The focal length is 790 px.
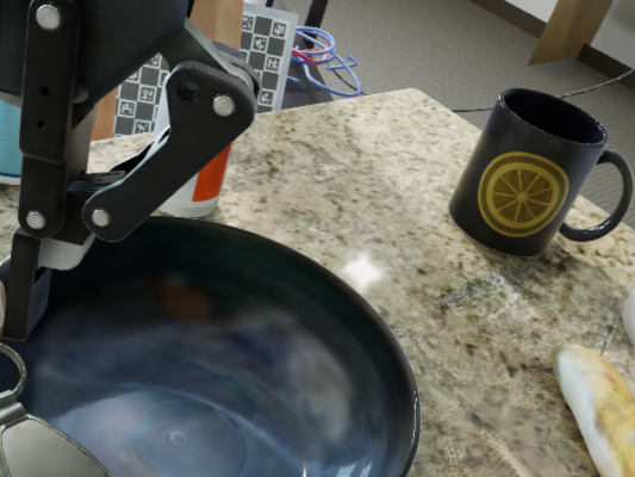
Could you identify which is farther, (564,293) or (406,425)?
(564,293)

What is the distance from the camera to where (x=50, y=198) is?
0.214 meters

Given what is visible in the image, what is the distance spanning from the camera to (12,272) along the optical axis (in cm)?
22.7

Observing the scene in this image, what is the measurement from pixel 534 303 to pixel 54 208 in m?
0.407

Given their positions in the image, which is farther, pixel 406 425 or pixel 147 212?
pixel 406 425

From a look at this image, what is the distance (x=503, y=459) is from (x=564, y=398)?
0.254 feet

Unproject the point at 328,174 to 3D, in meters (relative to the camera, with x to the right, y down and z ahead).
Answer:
(0.008, -0.049, 0.615)

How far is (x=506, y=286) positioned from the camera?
559 millimetres

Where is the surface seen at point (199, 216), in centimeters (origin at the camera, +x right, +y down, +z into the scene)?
(-7.7, -1.4, 51.6)

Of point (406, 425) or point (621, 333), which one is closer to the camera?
point (406, 425)

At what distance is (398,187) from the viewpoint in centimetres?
63.1

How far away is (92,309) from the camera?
1.255 feet

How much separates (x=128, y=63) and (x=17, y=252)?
65mm

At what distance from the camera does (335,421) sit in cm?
37.7

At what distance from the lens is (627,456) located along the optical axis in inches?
16.07

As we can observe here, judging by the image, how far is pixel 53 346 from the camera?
36.4 cm

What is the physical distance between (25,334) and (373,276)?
1.020 ft

